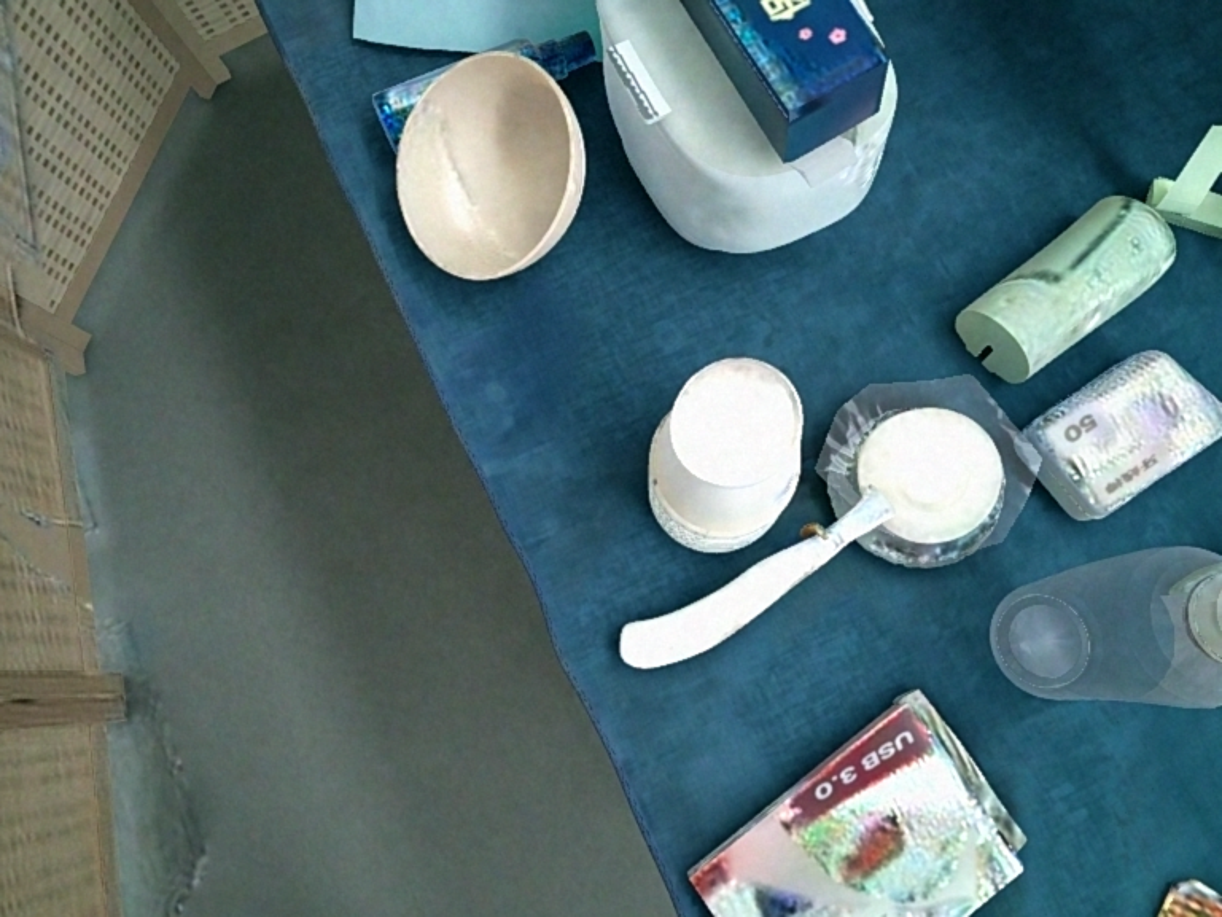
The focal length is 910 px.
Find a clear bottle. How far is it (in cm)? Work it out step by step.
Position in the image: (1068, 624)
Edge pixels: (1105, 559), (1105, 700)
Span in the image = 700 - 559 = 141 px
Actual span ≈ 6.1 cm
Depth = focal length × actual span / span in the image = 910 × 6.1 / 141 = 39.4 cm
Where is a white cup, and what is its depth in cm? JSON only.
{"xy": [742, 425], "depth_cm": 37.4}
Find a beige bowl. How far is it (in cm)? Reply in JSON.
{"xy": [463, 148], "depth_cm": 51.7}
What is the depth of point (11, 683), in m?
1.027
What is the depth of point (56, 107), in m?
1.184
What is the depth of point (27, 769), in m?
1.023
